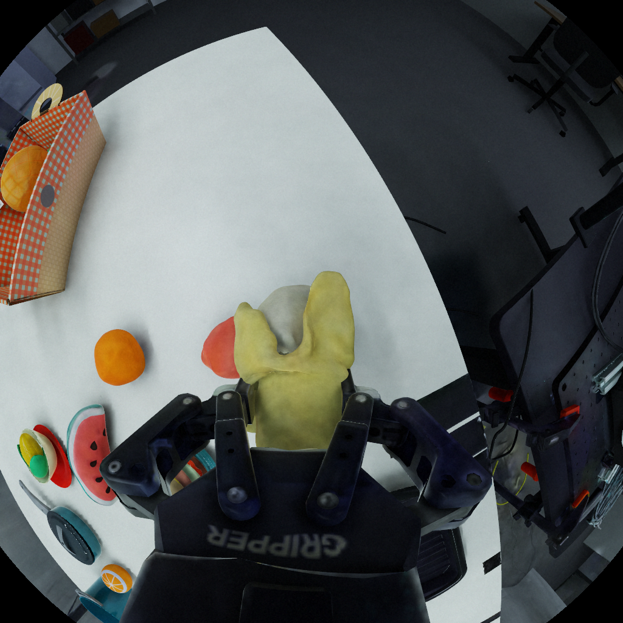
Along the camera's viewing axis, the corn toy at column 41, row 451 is 20.1 centimetres out.
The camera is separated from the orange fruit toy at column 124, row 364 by 20.5 centimetres.
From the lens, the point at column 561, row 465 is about 21.8 centimetres away.
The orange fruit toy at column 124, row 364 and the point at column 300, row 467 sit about 21.1 centimetres from each other.
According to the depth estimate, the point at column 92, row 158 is 23.6 centimetres from the camera.
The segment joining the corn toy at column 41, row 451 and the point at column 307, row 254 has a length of 45.1 centimetres.
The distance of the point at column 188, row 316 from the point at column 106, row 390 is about 14.5 centimetres.
